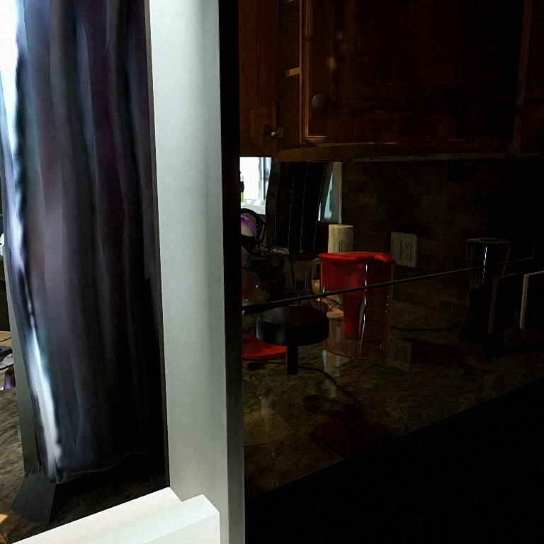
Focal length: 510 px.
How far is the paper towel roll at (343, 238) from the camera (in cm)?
169.3
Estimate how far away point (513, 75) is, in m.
1.015
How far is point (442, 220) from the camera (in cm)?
168.3
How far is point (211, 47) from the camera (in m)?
0.449
